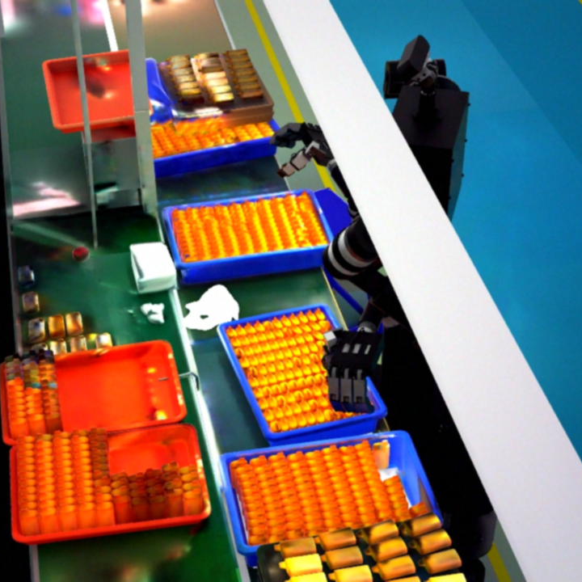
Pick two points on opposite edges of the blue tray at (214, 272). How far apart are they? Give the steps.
True size ≈ 47.2 cm
Edges: (169, 246), (328, 225)
Apparent size = sqrt((328 - 169)^2 + (246 - 225)^2) = 160 px
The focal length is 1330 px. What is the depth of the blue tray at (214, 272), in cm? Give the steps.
Distance from the camera = focal length * true size / apparent size = 1330 * 47.2 / 160 = 392.4 cm
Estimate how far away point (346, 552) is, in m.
2.79
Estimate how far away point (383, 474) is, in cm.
321.1
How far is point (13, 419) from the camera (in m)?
3.19
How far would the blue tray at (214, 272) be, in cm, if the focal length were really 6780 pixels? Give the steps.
Distance from the camera = focal length * true size / apparent size = 6780 * 47.2 / 160 = 2000.1 cm
